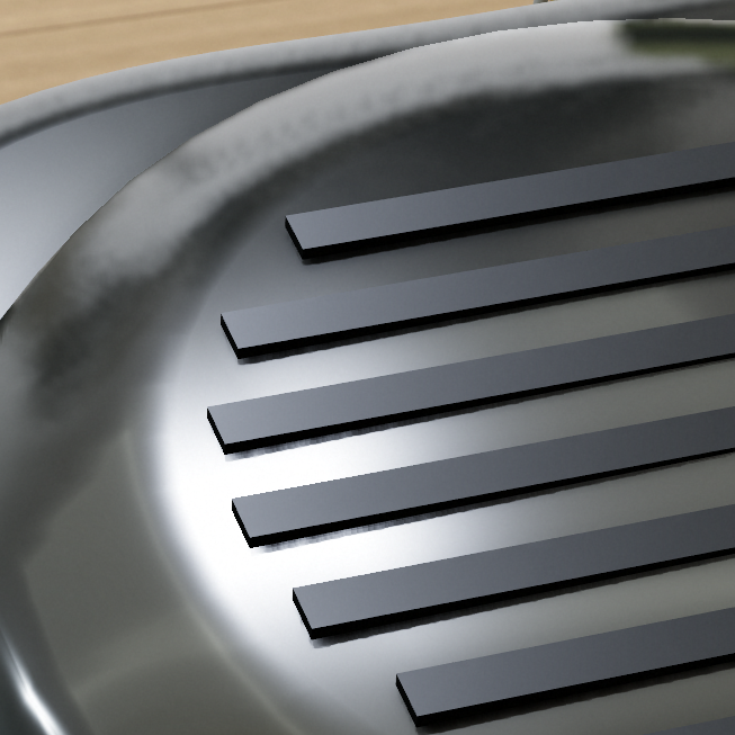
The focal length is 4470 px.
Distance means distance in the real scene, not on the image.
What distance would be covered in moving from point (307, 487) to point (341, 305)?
0.029 m

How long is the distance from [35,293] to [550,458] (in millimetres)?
62

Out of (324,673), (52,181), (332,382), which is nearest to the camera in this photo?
(324,673)

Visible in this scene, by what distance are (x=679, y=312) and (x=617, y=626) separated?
49 mm

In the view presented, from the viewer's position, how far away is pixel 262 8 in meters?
2.660

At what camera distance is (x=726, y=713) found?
0.419 meters

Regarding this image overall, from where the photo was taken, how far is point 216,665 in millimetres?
424

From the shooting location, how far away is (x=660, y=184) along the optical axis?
1.578 ft

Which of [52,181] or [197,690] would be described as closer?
[197,690]

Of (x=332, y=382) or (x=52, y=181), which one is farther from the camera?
(x=52, y=181)

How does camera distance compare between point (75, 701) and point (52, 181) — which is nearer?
point (75, 701)

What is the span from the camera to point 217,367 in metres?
0.456

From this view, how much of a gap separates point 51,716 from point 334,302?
0.062 meters

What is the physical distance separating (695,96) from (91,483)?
0.303 feet

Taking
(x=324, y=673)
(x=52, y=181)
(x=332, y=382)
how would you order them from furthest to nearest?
1. (x=52, y=181)
2. (x=332, y=382)
3. (x=324, y=673)

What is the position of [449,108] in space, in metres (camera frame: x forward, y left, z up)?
(0.494, -0.009, 0.029)

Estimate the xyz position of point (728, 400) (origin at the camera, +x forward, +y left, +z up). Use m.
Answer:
(0.454, -0.037, -0.003)

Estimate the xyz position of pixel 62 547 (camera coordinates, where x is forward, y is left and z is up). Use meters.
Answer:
(0.438, 0.030, -0.018)

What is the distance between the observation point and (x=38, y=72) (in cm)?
259.9

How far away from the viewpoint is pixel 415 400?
1.479 feet

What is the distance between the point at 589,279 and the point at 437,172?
25 millimetres

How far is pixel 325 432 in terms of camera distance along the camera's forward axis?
1.469 ft

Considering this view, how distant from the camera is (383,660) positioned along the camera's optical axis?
42.3cm
